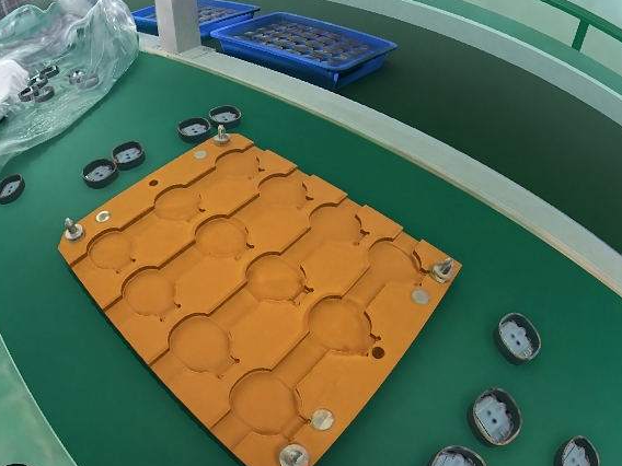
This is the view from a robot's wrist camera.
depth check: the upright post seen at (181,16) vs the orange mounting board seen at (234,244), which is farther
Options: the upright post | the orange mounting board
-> the upright post
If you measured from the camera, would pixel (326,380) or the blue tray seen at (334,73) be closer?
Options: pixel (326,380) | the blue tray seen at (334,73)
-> pixel (326,380)
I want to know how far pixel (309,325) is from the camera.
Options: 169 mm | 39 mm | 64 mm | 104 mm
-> 169 mm
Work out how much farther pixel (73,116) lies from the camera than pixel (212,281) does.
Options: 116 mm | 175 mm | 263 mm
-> 116 mm
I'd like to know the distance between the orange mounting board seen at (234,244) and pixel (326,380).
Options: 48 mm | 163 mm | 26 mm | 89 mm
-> 89 mm
